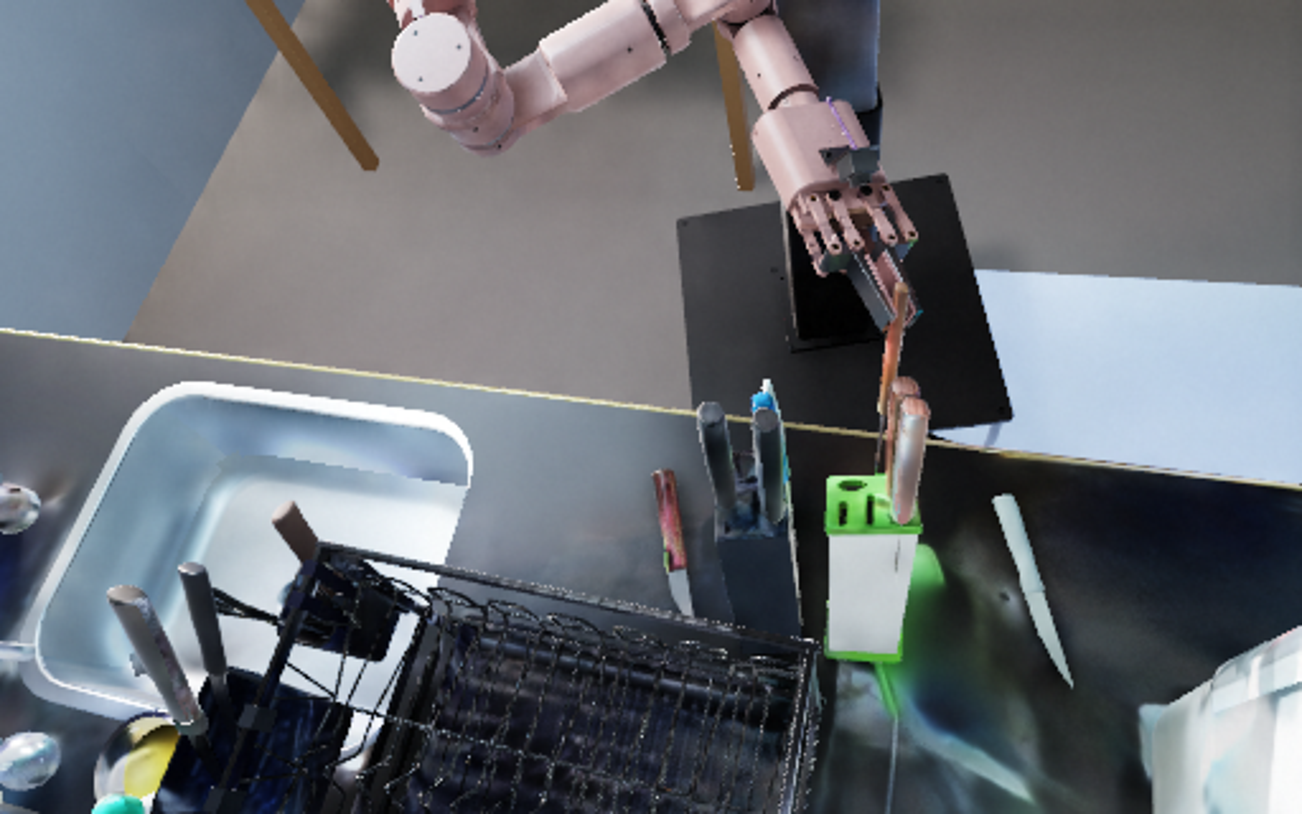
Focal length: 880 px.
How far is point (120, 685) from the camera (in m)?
1.095
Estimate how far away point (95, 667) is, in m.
1.092
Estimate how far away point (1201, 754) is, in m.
0.643
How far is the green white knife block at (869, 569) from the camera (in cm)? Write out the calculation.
Physical size ~ 6.6 cm
Endpoints: (829, 568), (910, 570)
Size in the image = sqrt((910 - 829)**2 + (570 - 568)**2) = 81 px
Depth = focal length * physical size / size in the image = 880 * 6.6 / 81 = 71.7 cm
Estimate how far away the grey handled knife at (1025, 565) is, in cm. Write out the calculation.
Physical size ~ 17.7 cm
Endpoints: (1002, 496), (1064, 676)
Size in the image = sqrt((1064 - 1002)**2 + (676 - 496)**2) = 190 px
Depth = focal length * physical size / size in the image = 880 * 17.7 / 190 = 82.0 cm
